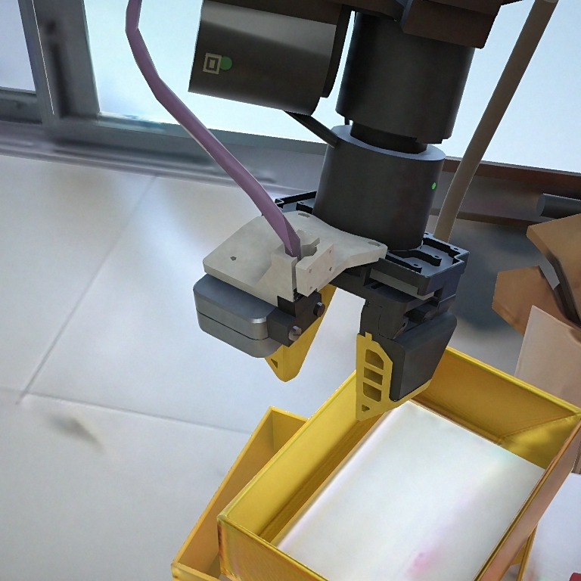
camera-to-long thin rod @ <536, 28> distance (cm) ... 83.3
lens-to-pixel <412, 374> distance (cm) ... 44.5
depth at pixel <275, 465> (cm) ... 47.6
